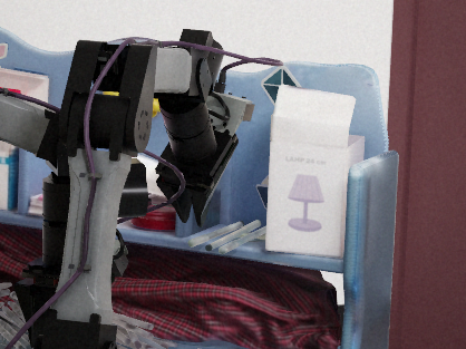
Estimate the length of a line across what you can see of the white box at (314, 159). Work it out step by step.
Physical size: about 21.1 cm
Edge pixels: (304, 254), (322, 91)
Size in pixels = sqrt((322 - 304)^2 + (254 - 91)^2) = 164 px
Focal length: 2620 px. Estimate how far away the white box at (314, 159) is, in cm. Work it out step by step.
Distance from the camera = focal length * physical size / size in pixels = 2620 * 21.1 / 164 = 337.1 cm
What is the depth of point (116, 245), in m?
3.305
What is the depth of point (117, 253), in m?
3.245
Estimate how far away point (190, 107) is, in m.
3.243
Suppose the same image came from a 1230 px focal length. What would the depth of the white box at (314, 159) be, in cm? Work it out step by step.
Distance from the camera = focal length * physical size / size in pixels = 1230 * 21.1 / 164 = 158.2 cm
